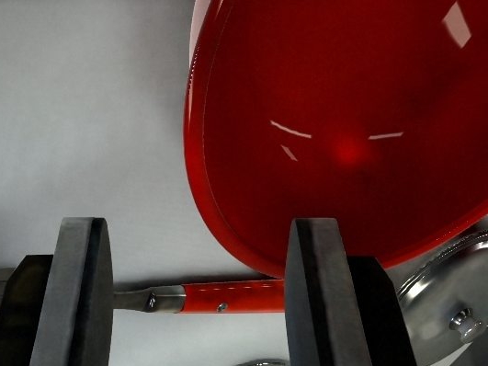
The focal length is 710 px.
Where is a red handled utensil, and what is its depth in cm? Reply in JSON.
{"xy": [201, 300], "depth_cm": 28.4}
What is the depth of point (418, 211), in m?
0.249
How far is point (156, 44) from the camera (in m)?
0.214
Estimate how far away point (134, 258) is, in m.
0.267
